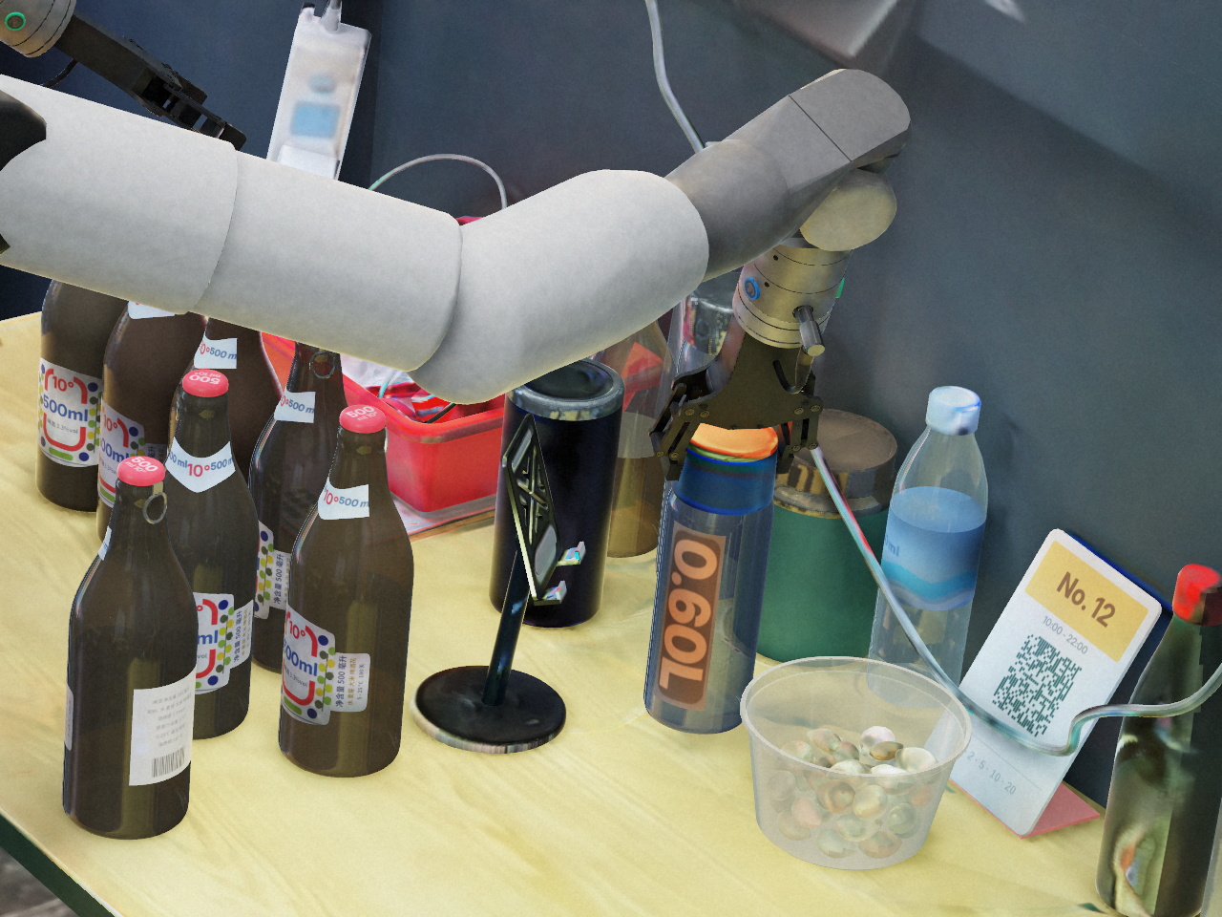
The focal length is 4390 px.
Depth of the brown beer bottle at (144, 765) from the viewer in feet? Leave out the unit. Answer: 8.5
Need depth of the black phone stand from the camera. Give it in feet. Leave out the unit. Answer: 9.0
